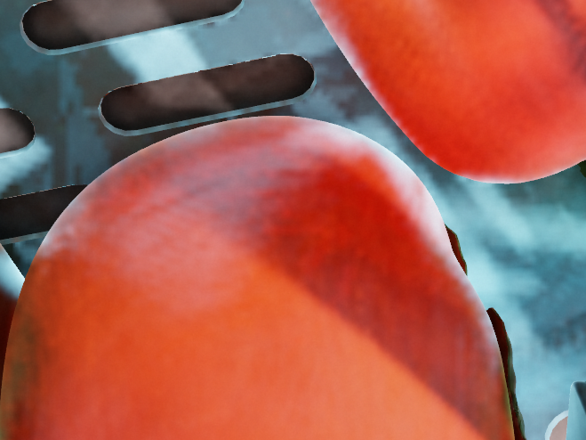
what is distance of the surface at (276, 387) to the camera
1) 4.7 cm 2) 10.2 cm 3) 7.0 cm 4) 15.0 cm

4)

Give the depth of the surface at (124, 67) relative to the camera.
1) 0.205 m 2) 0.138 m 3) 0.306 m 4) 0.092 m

1)

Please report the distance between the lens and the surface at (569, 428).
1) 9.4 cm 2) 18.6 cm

2)

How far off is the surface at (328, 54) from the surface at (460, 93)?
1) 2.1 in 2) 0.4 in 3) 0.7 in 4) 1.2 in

1)

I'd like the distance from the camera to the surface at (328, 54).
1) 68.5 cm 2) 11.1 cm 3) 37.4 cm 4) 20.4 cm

4)

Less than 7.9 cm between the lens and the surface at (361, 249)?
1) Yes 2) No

2)

